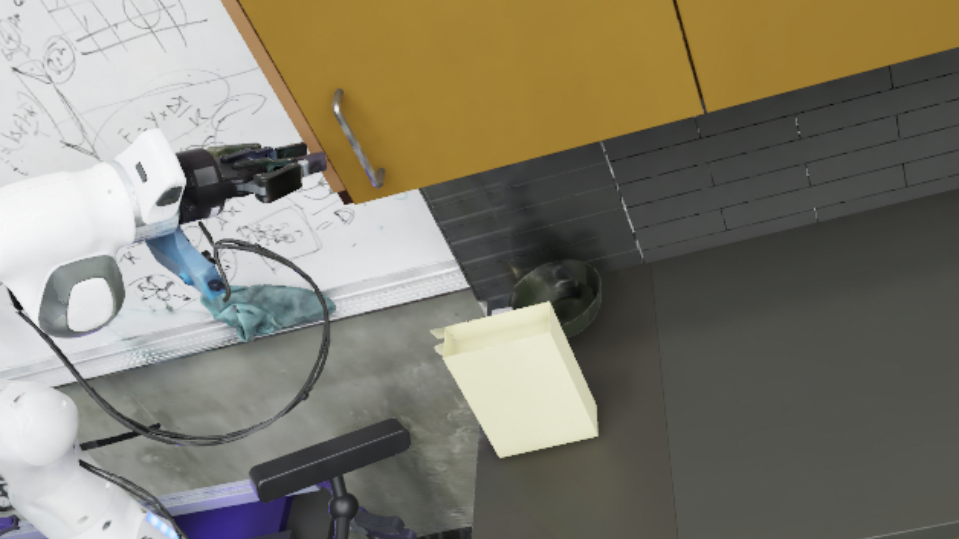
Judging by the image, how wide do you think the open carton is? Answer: 0.6 feet
